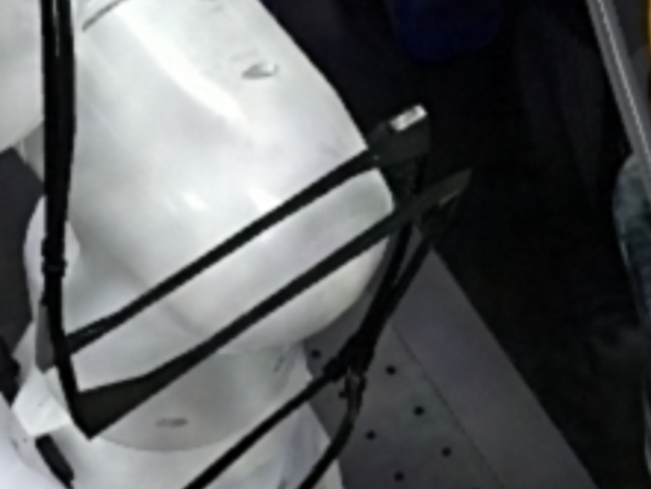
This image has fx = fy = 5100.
Tell me the distance from the viewpoint to the spot at pixel (228, 190).
A) 11 feet
B) 6 feet
C) 20 feet
B
The spot at pixel (581, 257) — depth?
A) 11 feet
B) 1 foot
C) 5 feet
D) 3 feet
A
How far is the spot at pixel (581, 257) away from the spot at pixel (163, 48)? Roughly is fine.
5 feet.
The spot at pixel (119, 243) — depth?
A) 9 feet
B) 6 feet
C) 14 feet
B
camera to the spot at pixel (304, 16) distance pls
A) 34 feet
B) 11 feet
C) 20 feet
D) 60 feet
B
Distance of the spot at pixel (228, 190) relative to the spot at pixel (516, 210)?
A) 5 feet
B) 2 feet
C) 8 feet
D) 3 feet
A
